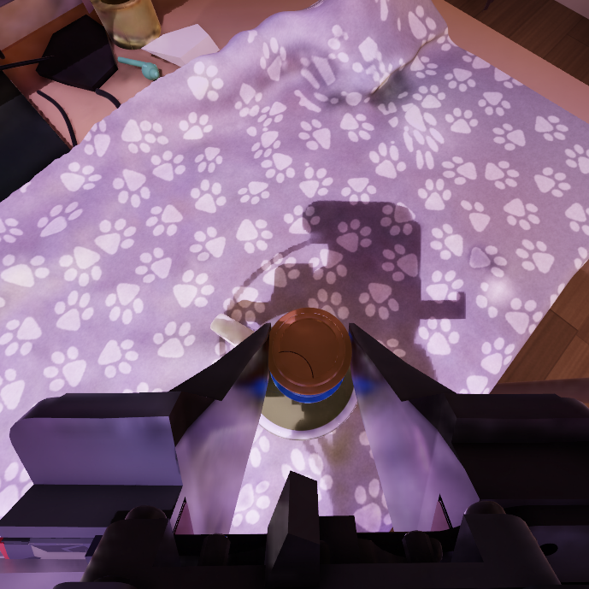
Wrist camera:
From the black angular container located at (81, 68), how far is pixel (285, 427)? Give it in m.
0.453
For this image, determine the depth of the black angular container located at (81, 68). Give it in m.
0.391
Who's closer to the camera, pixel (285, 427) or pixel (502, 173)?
pixel (285, 427)
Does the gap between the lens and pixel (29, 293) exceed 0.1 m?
yes
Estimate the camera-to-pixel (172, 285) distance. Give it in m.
0.314
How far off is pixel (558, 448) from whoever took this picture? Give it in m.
0.059
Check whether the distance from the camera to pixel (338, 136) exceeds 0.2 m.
yes
